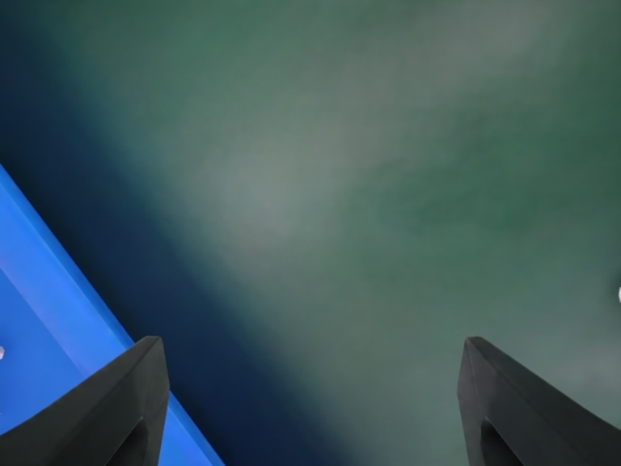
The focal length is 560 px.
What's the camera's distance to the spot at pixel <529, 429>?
approximately 0.075 meters

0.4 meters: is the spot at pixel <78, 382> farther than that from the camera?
no

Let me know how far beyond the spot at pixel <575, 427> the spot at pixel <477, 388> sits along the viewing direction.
approximately 0.028 meters

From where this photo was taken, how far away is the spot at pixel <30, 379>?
approximately 0.211 meters

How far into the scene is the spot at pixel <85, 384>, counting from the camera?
approximately 0.080 meters

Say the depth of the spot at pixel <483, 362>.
approximately 0.092 meters

